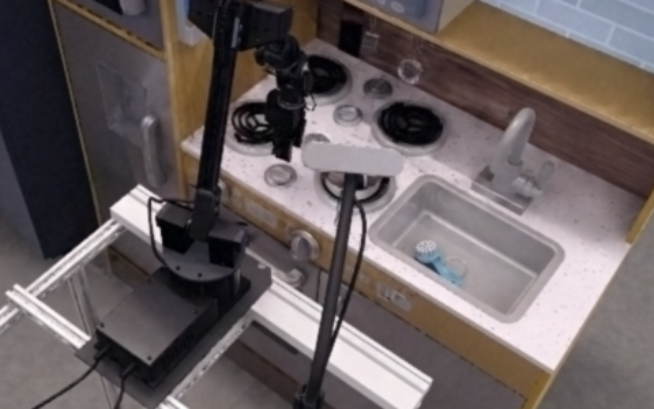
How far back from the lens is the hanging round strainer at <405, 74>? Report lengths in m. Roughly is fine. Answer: 1.3 meters, roughly.
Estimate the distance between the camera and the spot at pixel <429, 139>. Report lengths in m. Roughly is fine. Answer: Looks like 1.3 meters.
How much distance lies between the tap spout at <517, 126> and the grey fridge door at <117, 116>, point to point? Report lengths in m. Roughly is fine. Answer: About 0.7 meters, straight-line.
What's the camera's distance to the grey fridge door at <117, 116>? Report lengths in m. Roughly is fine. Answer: Close to 1.4 meters.
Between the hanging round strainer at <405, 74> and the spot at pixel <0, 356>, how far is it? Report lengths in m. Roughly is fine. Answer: Close to 1.1 meters.
